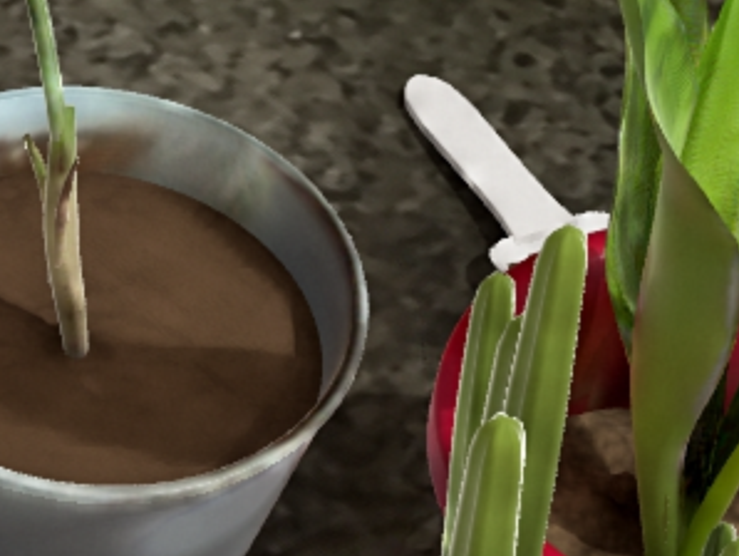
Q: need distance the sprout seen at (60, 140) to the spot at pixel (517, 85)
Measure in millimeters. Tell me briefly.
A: About 290 millimeters apart.
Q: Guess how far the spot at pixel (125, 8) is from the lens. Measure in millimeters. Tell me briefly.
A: Its depth is about 1381 millimeters.
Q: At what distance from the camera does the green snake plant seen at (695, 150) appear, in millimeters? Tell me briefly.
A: The camera is 1093 millimeters from the green snake plant seen at (695, 150).
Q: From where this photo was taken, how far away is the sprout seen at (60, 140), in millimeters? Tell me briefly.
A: About 1121 millimeters.
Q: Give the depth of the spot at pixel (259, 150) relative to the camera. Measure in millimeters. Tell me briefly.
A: Roughly 1192 millimeters.
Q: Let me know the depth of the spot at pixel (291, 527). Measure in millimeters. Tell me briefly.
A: Around 1249 millimeters.
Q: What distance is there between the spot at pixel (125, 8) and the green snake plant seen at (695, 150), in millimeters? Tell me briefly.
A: Straight line: 331 millimeters.
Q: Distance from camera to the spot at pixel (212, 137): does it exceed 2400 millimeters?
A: Nope.
